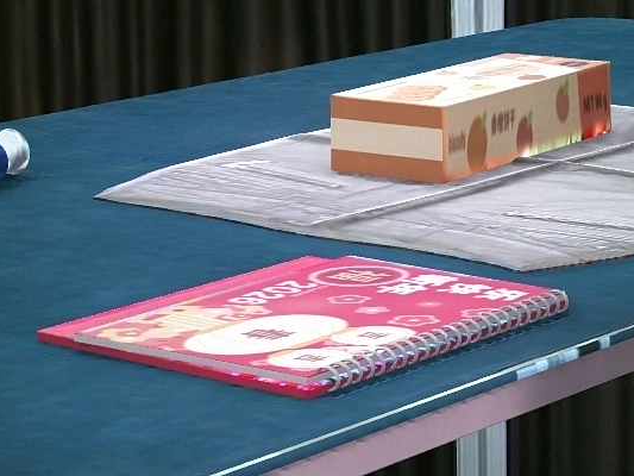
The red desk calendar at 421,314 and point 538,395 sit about 8 centimeters from each other.
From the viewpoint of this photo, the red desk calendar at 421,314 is 128 centimeters away.
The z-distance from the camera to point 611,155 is 172 centimeters.
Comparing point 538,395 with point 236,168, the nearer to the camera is point 538,395.
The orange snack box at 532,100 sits 171 centimeters from the camera.
